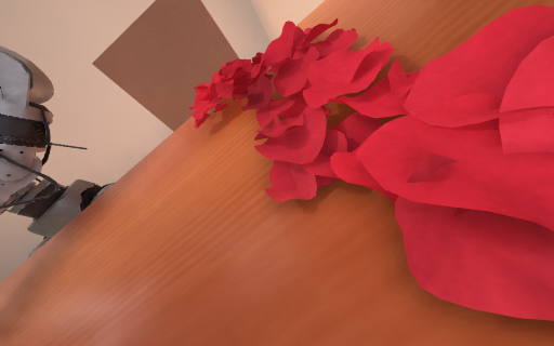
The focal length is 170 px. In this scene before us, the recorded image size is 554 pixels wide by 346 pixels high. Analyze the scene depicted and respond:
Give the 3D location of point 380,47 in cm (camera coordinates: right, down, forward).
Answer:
(6.3, -7.7, 10.1)

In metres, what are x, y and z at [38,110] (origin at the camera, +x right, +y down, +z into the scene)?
(-0.383, -0.100, 0.265)

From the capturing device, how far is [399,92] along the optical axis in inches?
2.83

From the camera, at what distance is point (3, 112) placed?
0.241 m

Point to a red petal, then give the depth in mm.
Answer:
(315,91), 97 mm

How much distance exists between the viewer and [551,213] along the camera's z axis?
0.101 feet

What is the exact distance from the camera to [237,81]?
0.145 meters

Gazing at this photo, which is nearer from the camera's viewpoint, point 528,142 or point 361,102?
point 528,142

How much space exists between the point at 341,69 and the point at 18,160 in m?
0.471

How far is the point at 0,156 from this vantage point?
0.235 metres

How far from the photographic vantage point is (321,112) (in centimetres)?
8.4

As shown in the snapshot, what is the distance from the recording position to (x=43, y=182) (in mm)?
391

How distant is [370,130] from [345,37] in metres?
0.086

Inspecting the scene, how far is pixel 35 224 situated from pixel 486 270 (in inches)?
27.57

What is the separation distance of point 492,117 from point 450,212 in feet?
0.084

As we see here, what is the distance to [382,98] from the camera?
0.076 meters

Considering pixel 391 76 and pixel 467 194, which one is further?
pixel 391 76
